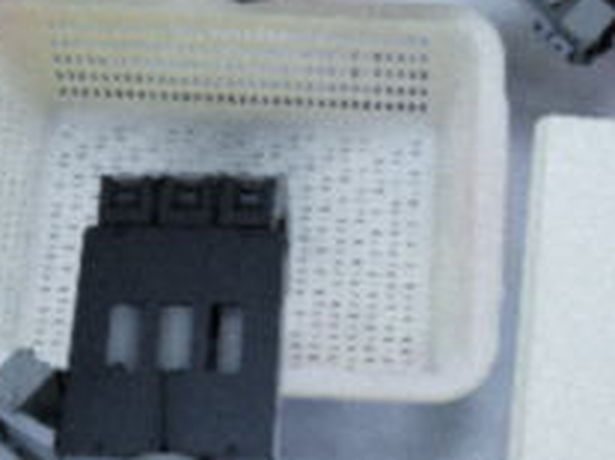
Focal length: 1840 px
- The spot at (444, 114) is less than 800 mm from camera, true?
1: No
2: Yes
- 1
- Would you say the spot at (129, 316) is behind the white basket near (453, 330), depth-wise, from the camera's view?
1: No
2: Yes
- 1
- Distance of the long white box near (595, 387) from camera < 2000 mm?
1: No
2: Yes
- 2
